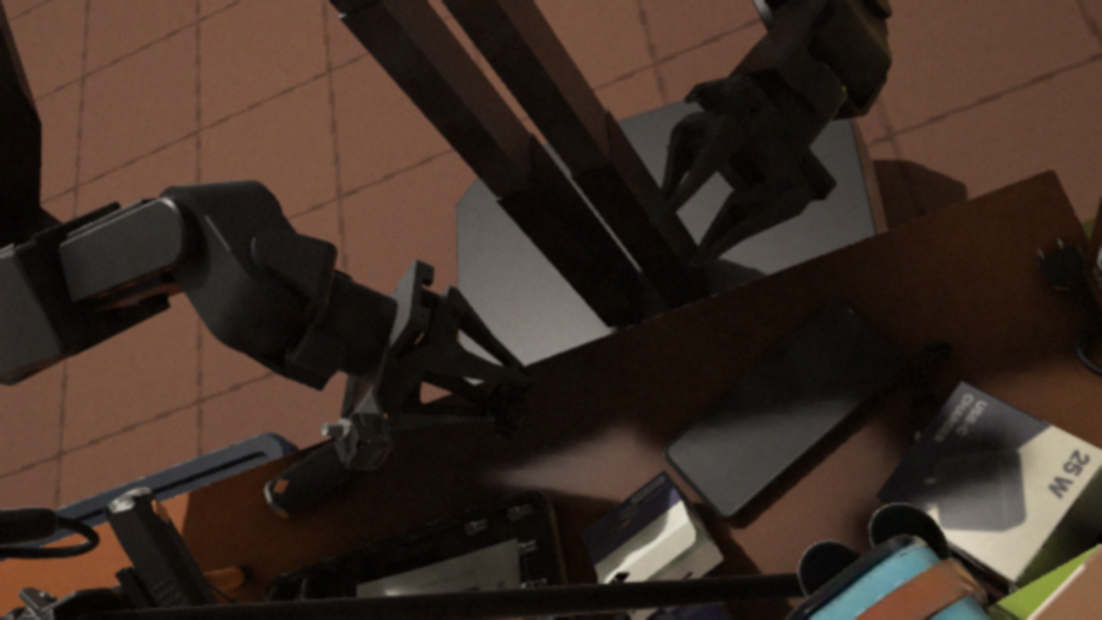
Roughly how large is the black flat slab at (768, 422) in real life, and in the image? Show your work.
Real size ≈ 17.0 cm
Endpoints: (692, 490), (874, 331)
Size in the image = √((874 − 692)² + (490 − 331)²) = 242 px
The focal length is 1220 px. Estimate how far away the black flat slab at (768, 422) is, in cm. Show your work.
Distance from the camera = focal length × real size ÷ size in the image = 1220 × 17.0 ÷ 242 = 85.7 cm
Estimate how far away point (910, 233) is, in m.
0.889
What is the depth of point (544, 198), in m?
1.399
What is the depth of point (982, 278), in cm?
85.1
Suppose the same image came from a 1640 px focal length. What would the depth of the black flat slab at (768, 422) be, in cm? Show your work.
Distance from the camera = focal length × real size ÷ size in the image = 1640 × 17.0 ÷ 242 = 115.2 cm
